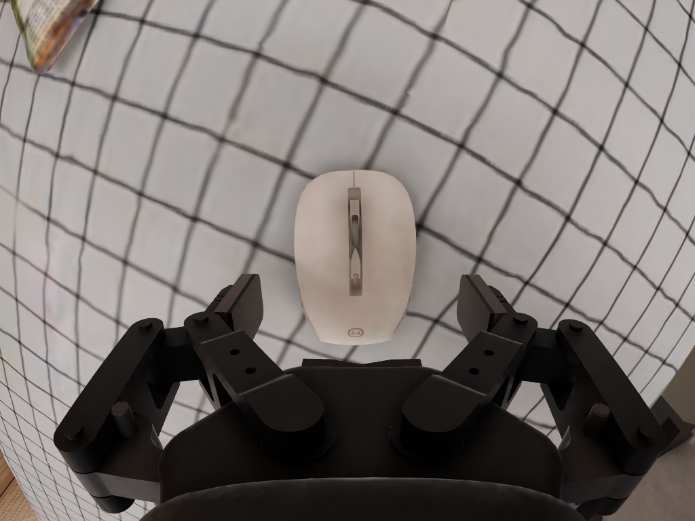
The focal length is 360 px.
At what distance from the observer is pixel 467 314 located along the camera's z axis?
0.136 metres

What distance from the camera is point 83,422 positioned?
5.9 centimetres

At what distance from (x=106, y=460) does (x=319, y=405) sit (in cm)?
5.2

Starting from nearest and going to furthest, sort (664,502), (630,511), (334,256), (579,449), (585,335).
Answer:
1. (579,449)
2. (585,335)
3. (334,256)
4. (664,502)
5. (630,511)

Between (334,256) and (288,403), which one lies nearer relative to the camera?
(288,403)

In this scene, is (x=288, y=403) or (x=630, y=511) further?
(x=630, y=511)

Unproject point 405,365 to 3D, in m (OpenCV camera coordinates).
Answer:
(0.015, 0.027, 0.088)

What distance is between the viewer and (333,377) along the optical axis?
8.3cm

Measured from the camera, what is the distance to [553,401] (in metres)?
0.094

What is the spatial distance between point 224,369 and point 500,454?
61mm

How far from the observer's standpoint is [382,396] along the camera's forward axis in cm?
7.6

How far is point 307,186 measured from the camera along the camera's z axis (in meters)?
0.170

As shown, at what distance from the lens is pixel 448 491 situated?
0.028m

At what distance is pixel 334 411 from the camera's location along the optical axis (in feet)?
0.236

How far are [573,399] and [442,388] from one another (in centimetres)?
4.9

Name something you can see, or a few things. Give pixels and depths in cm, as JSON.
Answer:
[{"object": "white mouse", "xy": [369, 231], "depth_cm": 16.1}]

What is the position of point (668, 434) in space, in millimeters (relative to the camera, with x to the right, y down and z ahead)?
(344, 186, 241)

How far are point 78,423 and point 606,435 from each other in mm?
119
